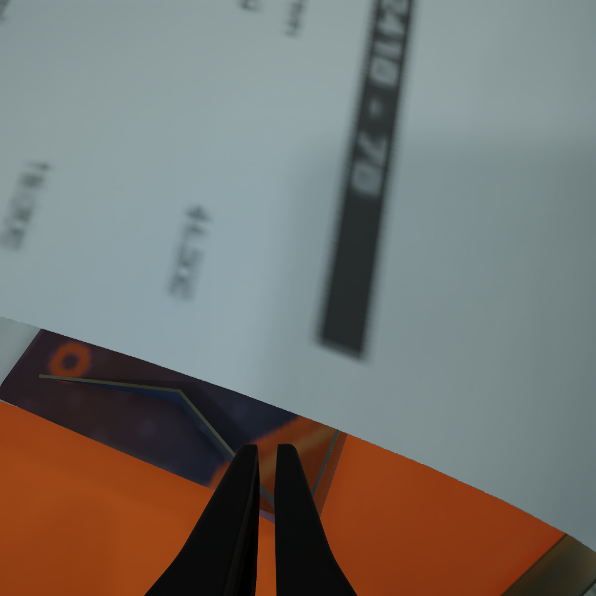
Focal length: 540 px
How far away does the spot at pixel (263, 68) sit from the point where this was shot (inches)? Digits only.
2.5
How far away does the spot at pixel (586, 106) sit from the point where this was shot (inches)? Digits only.
2.8
How far away does the spot at pixel (191, 593) sit from the point where this was shot (inches)? Digits only.
2.6
How far away does the spot at pixel (457, 209) sit from the point where this was shot (inches)? Digits only.
2.4
How far away does the spot at pixel (355, 95) sit from the point where this was shot (inches)? Digits only.
2.5
How far away does the spot at pixel (453, 352) sit from the point where this was shot (inches)? Digits only.
2.2
Give the depth of the spot at pixel (236, 62) relative to the camera. In inches, please. Digits only.
2.5
